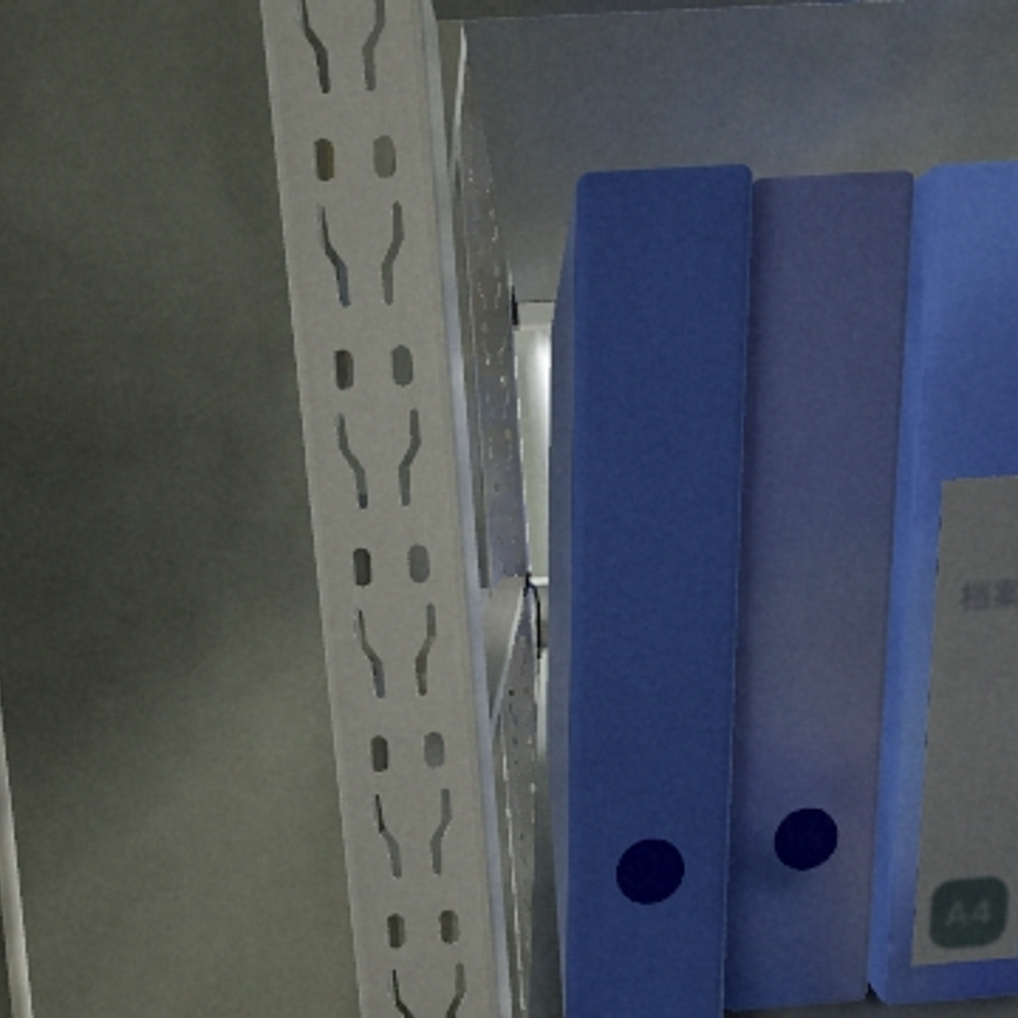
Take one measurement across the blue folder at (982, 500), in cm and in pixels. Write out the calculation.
Physical span ≈ 31.4 cm
Endpoints: (949, 1000), (1005, 161)
Span in the image = √((1005 − 949)² + (1000 − 161)²) = 841 px
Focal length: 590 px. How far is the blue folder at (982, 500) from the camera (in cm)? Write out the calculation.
Depth = focal length × physical span ÷ span in the image = 590 × 31.4 ÷ 841 = 22.0 cm
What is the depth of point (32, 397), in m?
0.290
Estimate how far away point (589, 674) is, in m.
0.209
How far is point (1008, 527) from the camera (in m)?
0.216
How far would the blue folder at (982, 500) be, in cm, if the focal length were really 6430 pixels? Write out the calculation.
Depth = focal length × physical span ÷ span in the image = 6430 × 31.4 ÷ 841 = 240.1 cm
